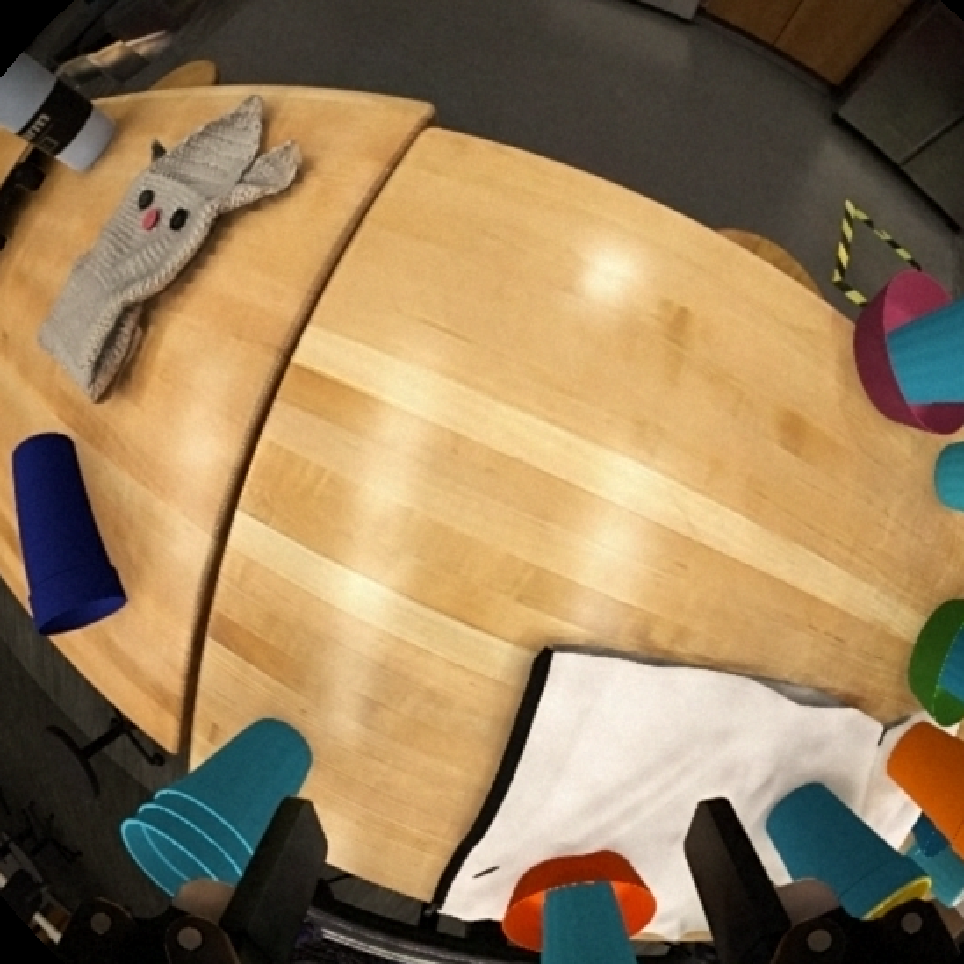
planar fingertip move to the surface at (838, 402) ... right by 233 millimetres, then up by 105 millimetres
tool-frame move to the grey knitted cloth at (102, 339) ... left by 309 millimetres, then up by 161 millimetres, then forward by 171 millimetres
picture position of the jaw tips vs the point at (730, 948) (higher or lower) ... higher
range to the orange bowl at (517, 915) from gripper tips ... 317 millimetres
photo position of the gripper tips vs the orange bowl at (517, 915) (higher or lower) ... higher
